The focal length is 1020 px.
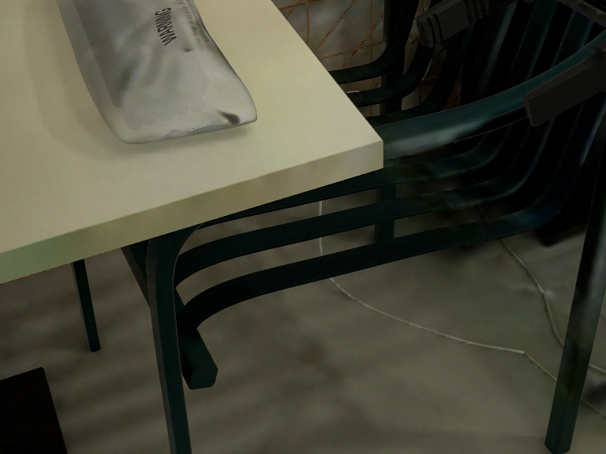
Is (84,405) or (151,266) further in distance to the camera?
(84,405)

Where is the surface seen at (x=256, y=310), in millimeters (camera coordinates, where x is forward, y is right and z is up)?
(1602, -73, -132)

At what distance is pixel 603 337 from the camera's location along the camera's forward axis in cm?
152.4

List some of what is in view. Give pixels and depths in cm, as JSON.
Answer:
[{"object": "chair", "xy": [187, 352], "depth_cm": 98.8}, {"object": "cable", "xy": [559, 340], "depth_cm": 151.7}]

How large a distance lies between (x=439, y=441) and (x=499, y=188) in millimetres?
400

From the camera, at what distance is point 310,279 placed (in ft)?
3.40

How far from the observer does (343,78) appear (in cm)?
137.3

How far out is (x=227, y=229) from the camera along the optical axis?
1.75 metres

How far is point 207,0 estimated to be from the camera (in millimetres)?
840

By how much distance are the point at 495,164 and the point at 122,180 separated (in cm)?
118.4

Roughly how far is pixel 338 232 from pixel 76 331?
0.65m

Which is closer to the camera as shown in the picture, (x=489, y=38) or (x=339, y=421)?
(x=489, y=38)

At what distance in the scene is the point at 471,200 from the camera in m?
1.17

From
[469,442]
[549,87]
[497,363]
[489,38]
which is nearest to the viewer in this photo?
[549,87]

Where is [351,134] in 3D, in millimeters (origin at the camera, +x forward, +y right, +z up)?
(693, 33, 63)

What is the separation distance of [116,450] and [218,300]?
1.650 ft

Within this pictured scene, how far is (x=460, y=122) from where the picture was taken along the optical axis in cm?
91.8

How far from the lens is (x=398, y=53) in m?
1.38
